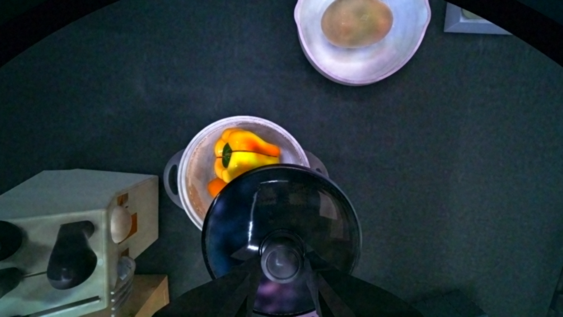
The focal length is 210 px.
[request] Where along the depth axis is the surface at x=251, y=249, counting from the camera?
(a) 2.9 inches (b) 5.8 inches (c) 1.5 inches
[reply] b
[request] Depth of the grey-green block at x=459, y=304 from the viewer?
(a) 18.4 inches (b) 9.5 inches
[reply] b
[request] Nearer to camera: the surface at x=274, y=209, or the toy knife at x=71, y=272?
(a) the toy knife at x=71, y=272 (b) the surface at x=274, y=209
[reply] a
[request] Give me the depth of the surface at x=409, y=218.
(a) 4.7 inches (b) 20.5 inches (c) 43.1 inches (d) 9.8 inches
[reply] d
[request] I'm wondering how far the grey-green block at x=459, y=304 is from the toy knife at x=71, y=272.
(a) 6.2 inches (b) 13.7 inches
[reply] b
